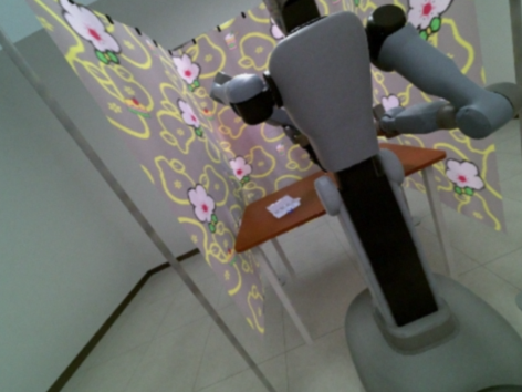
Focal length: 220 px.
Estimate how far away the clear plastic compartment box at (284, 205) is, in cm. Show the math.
Physical size ≈ 14.9 cm
Edge pixels: (272, 213), (297, 198)
Apparent size = √((297 - 272)² + (213 - 198)²) = 29 px
Distance = focal length · physical size / apparent size = 220 · 14.9 / 29 = 113.0 cm
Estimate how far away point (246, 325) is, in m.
1.57
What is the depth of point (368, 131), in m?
0.62
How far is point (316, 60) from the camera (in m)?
0.53
